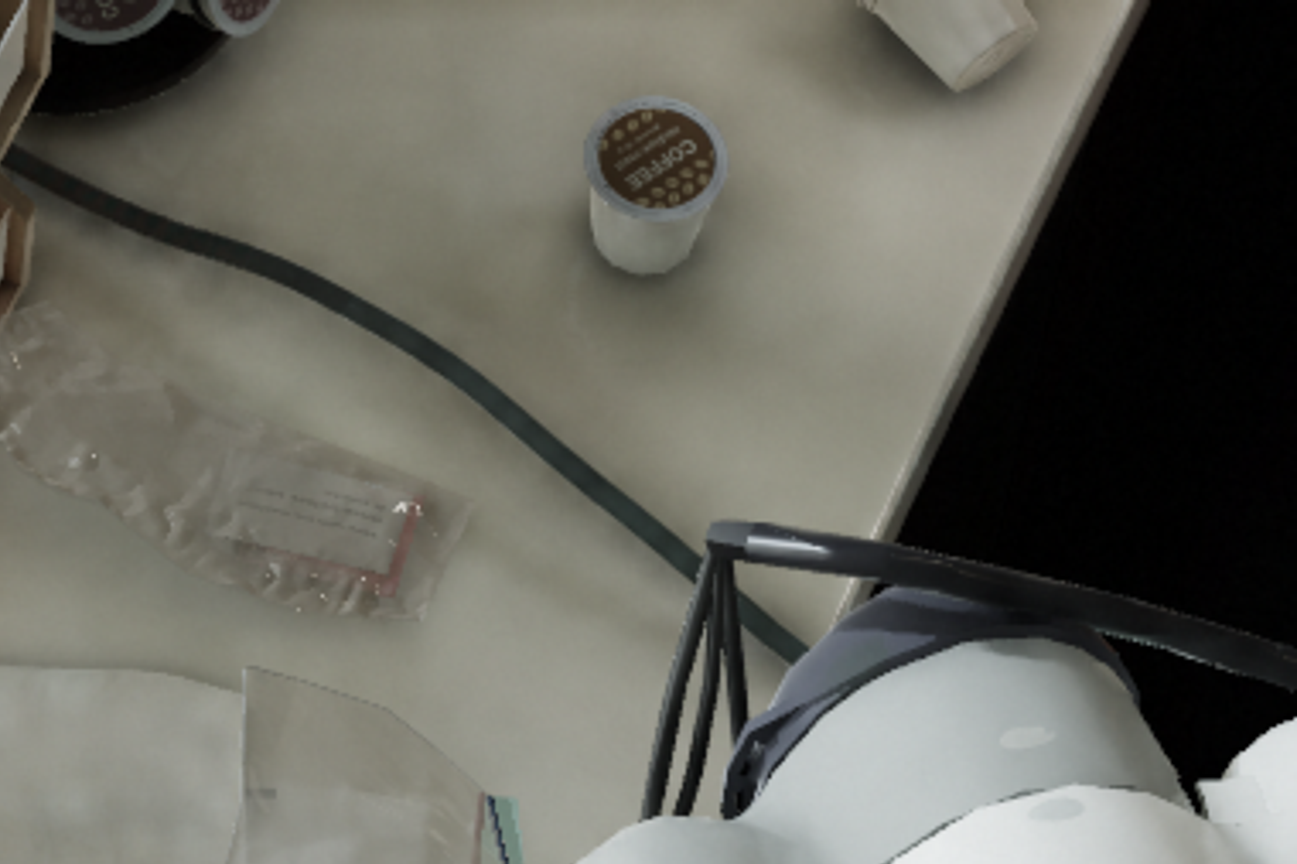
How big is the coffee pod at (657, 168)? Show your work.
Physical span ~ 6.1 cm
Edges: (657, 95), (657, 272)
Apparent span = 272 - 95 = 177 px
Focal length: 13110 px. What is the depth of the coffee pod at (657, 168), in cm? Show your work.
Distance from the camera = focal length * physical span / apparent span = 13110 * 6.1 / 177 = 451.8 cm
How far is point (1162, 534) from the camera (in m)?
5.42
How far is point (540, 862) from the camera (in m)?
4.34
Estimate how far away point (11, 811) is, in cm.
434.2
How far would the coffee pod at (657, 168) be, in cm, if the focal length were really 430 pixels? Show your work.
Distance from the camera = focal length * physical span / apparent span = 430 * 6.1 / 177 = 14.8 cm
